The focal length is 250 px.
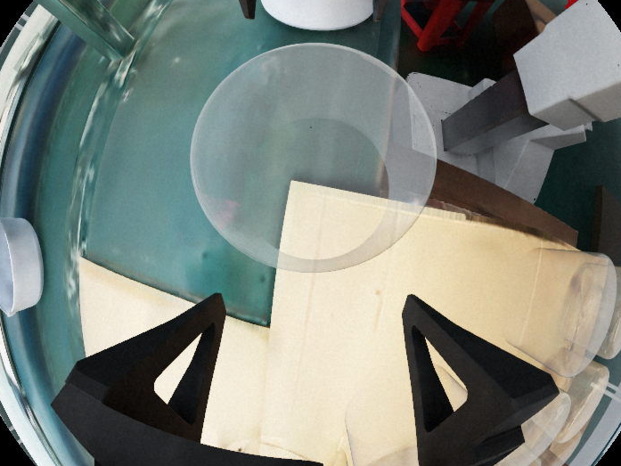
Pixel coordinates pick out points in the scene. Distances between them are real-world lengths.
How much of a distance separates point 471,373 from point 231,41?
392 mm

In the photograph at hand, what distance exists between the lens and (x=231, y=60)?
0.853 ft

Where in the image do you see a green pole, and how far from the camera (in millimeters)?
(112, 39), 208 millimeters

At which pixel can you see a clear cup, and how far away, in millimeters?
(274,101), 134 millimeters

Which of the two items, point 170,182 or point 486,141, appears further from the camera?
point 486,141

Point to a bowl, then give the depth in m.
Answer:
(36,277), 0.237 m

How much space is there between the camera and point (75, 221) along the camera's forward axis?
0.258m

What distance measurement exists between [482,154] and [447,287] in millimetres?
731

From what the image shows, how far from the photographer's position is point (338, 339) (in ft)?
0.857

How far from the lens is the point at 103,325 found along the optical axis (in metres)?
0.261

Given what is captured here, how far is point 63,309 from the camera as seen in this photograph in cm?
26.8

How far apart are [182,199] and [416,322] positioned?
0.270m

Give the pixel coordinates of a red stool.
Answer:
(440, 3)

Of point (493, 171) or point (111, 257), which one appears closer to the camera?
point (111, 257)

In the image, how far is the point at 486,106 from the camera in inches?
19.54

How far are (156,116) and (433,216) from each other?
364 millimetres

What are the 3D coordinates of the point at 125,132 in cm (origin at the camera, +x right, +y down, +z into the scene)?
(-25.4, -13.7, 25.9)

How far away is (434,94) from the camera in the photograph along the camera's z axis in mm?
747

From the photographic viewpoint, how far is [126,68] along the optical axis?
252 millimetres

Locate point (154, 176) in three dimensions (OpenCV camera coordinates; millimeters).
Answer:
(-192, -69, 263)
